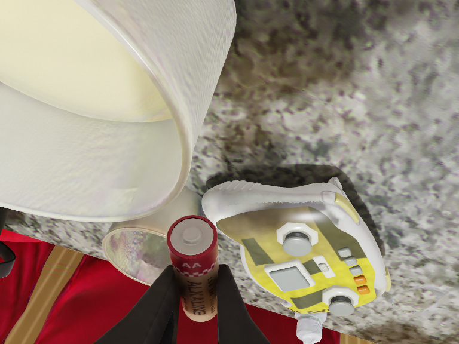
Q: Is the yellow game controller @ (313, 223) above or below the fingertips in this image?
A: The yellow game controller @ (313, 223) appears above the fingertips in the image.
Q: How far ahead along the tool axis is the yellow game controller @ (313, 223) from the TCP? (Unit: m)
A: Something like 0.099 metres.
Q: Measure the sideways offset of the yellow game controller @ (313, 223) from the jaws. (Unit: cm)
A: About 6.3 centimetres right.
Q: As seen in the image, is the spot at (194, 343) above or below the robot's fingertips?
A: The spot at (194, 343) appears below the robot's fingertips in the image.
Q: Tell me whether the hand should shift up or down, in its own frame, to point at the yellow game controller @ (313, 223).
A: It's down in the gripper's frame.
